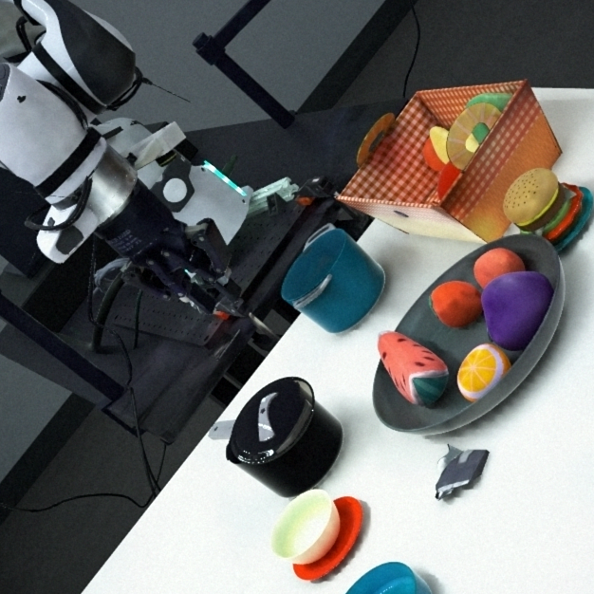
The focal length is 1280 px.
As for the cream bowl at pixel [315, 508] and the blue pot at pixel [336, 298], the farther away is the blue pot.
Straight-line distance, the cream bowl at pixel [315, 508] to the toy hamburger at pixel [536, 187]: 0.4 meters.
The real-world distance between the blue pot at pixel [336, 298] and the point at [29, 287] is approximately 1.1 meters.
The camera depth at the red watermelon slice at pixel [419, 375] is 1.3 meters.
